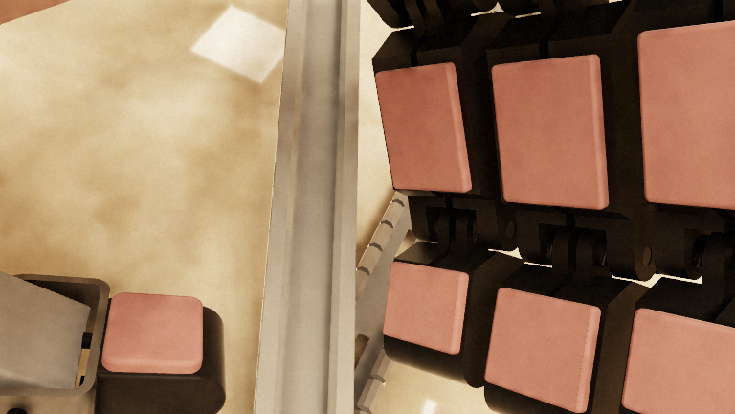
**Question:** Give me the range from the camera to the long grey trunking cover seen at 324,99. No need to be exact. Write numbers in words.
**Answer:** twenty-one centimetres

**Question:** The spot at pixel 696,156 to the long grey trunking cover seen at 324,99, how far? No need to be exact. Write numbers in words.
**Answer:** twelve centimetres

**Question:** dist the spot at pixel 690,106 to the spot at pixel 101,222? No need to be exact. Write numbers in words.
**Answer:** twenty-one centimetres

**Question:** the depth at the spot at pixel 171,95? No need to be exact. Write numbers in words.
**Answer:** twenty-eight centimetres

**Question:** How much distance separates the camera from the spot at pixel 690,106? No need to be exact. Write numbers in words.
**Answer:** eleven centimetres

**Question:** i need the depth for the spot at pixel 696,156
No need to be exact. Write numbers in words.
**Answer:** eleven centimetres

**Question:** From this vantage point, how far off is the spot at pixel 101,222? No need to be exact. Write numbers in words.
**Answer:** twenty-four centimetres

